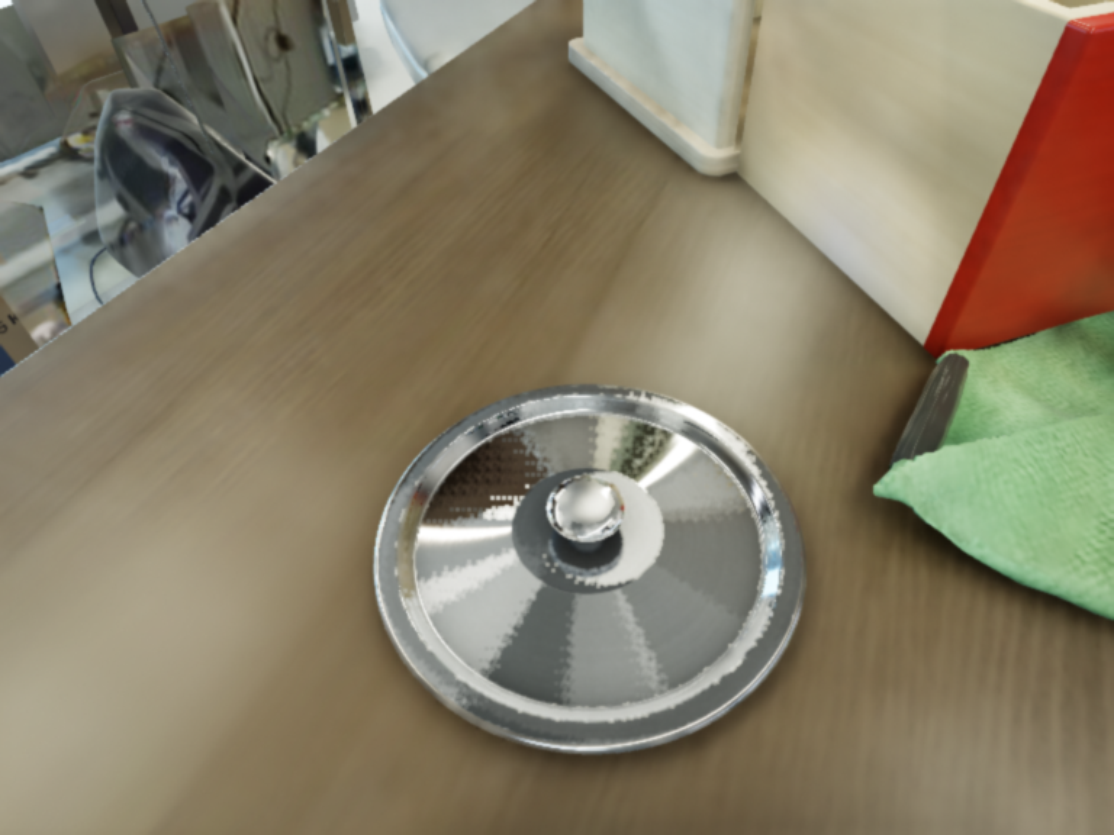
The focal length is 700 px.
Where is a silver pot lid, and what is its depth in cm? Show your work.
Pixel: (638, 557)
Edge pixels: (374, 568), (806, 568)
Apparent size = 806 - 374 = 432 px
True size: about 9.6 cm
Depth = focal length * true size / apparent size = 700 * 9.6 / 432 = 15.6 cm
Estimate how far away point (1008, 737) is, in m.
0.13
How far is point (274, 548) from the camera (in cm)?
16.7
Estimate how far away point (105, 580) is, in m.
0.16
